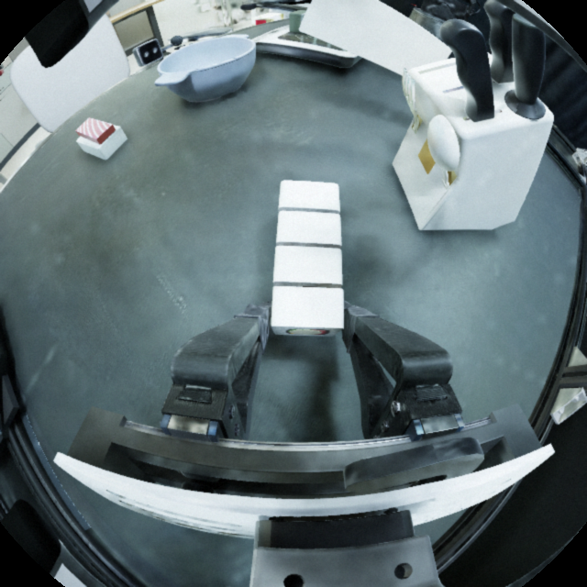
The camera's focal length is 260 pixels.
**Question:** By how much, and which way, is the white block @ (x=290, y=196) off to the side of the gripper? (in m) Use signs: + is right.
**Answer:** -0.009

**Question:** I want to know the distance between the gripper fingertips and the blue-grey bowl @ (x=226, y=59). (in m)
**Answer:** 0.354

**Question:** How much approach distance remains between the fingertips and the white block @ (x=290, y=196)? (in m)
**Answer:** 0.032

